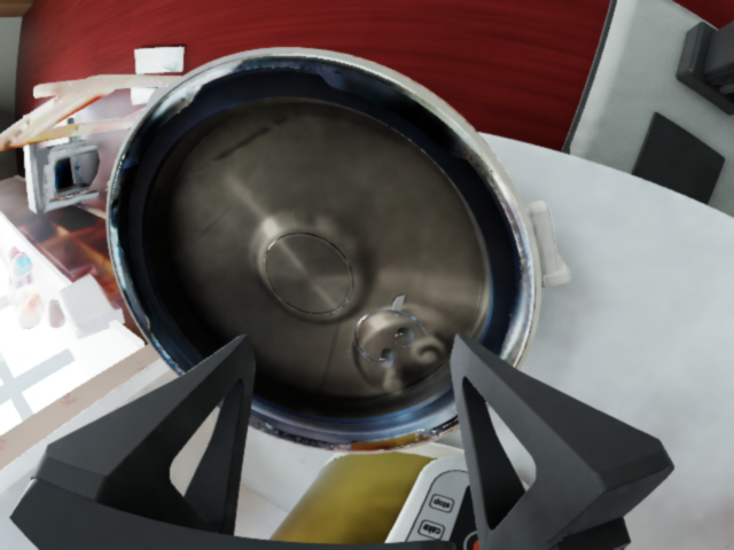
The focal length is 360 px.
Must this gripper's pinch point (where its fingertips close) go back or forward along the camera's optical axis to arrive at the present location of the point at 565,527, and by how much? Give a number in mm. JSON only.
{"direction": "back", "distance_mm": 71}

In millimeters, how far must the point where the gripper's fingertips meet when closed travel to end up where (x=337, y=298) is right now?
110

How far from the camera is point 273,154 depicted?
18.1 cm

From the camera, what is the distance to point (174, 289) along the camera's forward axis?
0.24m

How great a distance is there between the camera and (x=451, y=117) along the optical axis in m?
0.12

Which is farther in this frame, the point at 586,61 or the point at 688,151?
the point at 586,61

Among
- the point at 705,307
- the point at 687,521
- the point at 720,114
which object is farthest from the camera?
the point at 720,114

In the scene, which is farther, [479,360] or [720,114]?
[720,114]

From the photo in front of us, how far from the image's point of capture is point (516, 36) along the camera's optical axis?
722mm

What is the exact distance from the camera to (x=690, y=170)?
0.50 meters

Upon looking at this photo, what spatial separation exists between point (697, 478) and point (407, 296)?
0.33 metres

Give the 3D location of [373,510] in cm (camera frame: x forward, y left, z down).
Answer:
(22.1, -0.5, 17.1)

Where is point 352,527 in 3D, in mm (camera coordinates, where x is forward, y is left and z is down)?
(209, 10, 178)

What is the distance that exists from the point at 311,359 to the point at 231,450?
6.46 inches

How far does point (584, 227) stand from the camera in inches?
7.48

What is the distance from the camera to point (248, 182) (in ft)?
0.64

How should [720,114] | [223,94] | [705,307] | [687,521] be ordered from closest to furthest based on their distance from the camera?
[223,94]
[705,307]
[687,521]
[720,114]

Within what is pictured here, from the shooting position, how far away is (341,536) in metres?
0.20

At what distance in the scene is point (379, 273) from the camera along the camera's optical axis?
0.21 m

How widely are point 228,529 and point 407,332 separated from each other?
0.16 meters

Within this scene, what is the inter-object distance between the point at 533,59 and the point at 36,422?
4.817 ft

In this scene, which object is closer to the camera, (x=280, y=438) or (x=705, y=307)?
(x=705, y=307)

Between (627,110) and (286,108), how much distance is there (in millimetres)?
718

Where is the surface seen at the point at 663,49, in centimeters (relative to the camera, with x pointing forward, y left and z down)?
(44.5, -60.3, -45.8)

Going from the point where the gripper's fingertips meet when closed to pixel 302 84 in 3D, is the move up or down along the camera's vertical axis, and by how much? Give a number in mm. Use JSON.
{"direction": "up", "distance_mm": 106}

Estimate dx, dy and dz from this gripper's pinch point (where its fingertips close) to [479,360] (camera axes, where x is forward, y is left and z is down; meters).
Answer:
(-0.026, -0.035, -0.002)

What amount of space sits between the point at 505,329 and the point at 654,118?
0.69m
